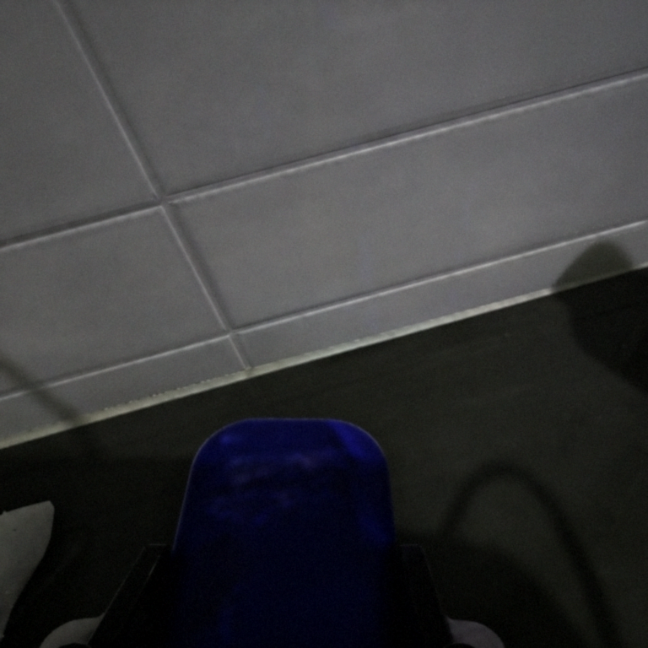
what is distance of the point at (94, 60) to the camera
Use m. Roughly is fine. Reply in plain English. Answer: It's about 0.13 m away.
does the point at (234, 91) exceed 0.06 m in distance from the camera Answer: Yes.
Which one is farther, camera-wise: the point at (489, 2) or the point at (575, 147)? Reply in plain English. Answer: The point at (575, 147), by depth.
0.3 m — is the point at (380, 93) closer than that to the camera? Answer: Yes.
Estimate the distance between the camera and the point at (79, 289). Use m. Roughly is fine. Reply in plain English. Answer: 0.18 m, roughly.
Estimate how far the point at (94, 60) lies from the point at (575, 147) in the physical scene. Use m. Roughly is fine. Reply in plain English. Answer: Around 0.17 m.
